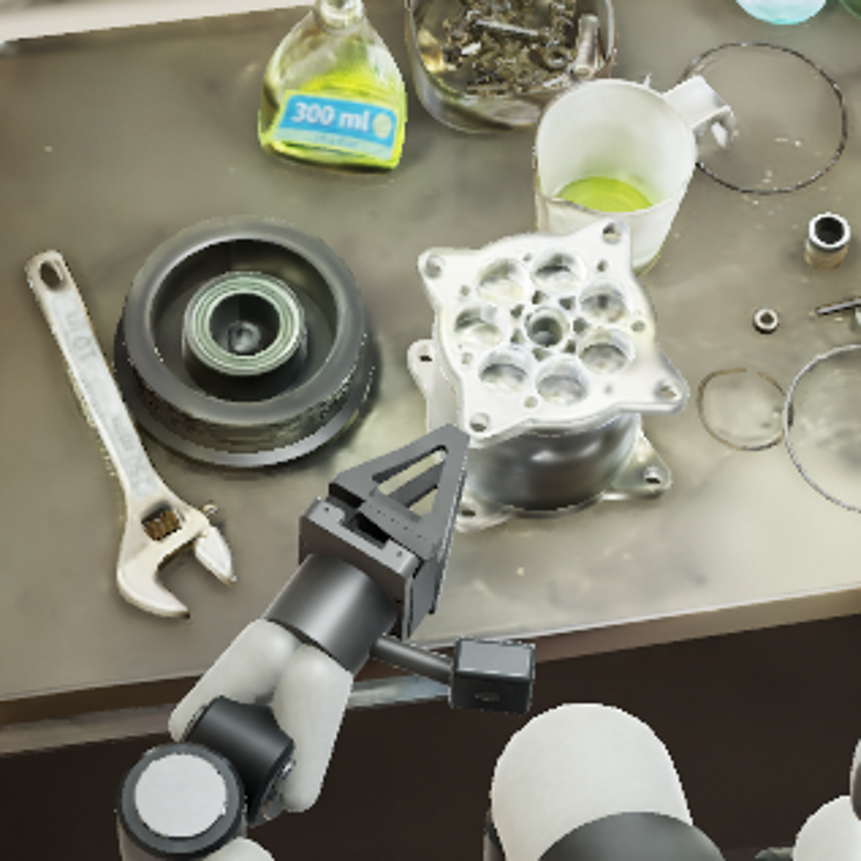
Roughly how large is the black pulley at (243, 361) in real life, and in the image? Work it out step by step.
True size: about 14.6 cm
Edges: (243, 214), (243, 472)
Size in the image = 472 - 214 = 258 px
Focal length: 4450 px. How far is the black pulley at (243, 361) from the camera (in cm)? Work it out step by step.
Distance = focal length * true size / size in the image = 4450 * 14.6 / 258 = 251.8 cm
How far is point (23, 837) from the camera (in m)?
2.991
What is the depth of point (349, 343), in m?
2.432
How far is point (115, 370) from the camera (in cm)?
245.4
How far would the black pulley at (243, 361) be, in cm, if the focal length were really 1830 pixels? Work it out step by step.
Distance = focal length * true size / size in the image = 1830 * 14.6 / 258 = 103.6 cm
